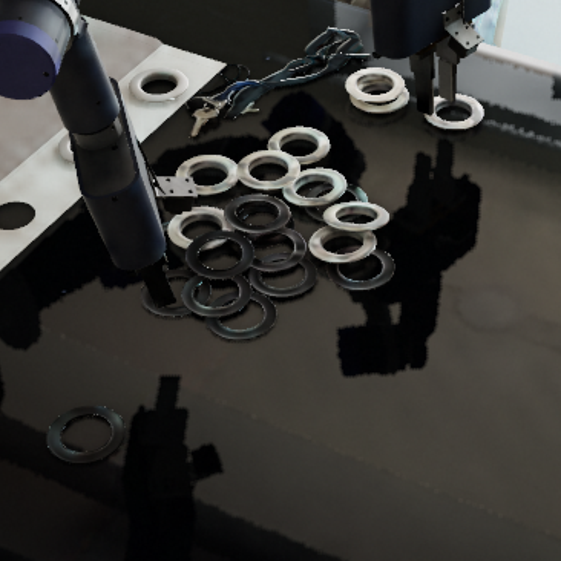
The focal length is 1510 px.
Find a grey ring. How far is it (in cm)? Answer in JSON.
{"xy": [55, 426], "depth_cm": 129.6}
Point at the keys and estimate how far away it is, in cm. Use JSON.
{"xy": [244, 97], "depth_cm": 168.6}
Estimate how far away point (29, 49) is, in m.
1.05
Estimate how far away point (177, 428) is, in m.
1.30
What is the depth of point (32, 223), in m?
1.50
